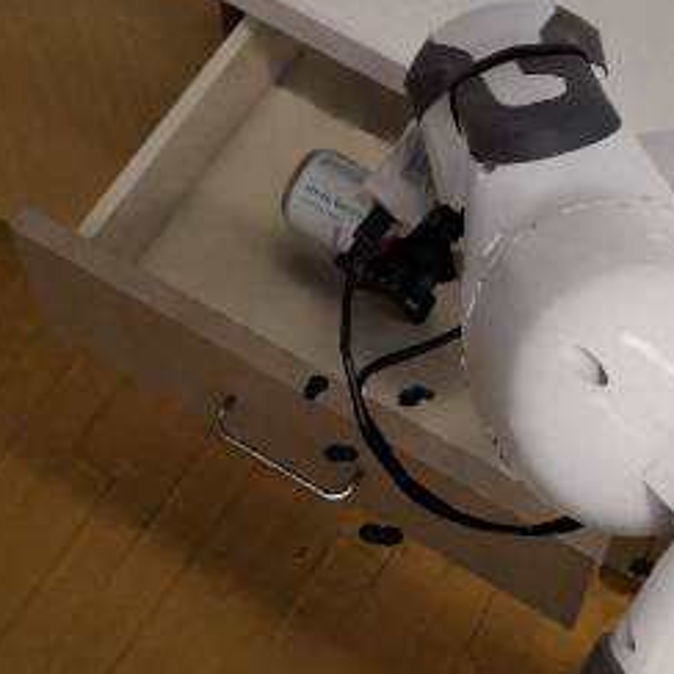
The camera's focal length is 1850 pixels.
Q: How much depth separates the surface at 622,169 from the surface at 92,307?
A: roughly 0.55 m
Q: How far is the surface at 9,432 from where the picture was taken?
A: roughly 2.04 m
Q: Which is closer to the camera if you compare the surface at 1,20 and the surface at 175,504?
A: the surface at 1,20
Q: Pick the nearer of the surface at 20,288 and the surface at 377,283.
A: the surface at 377,283
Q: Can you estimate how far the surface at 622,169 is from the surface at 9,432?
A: roughly 1.42 m
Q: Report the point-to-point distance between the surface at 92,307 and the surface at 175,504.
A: roughly 0.77 m
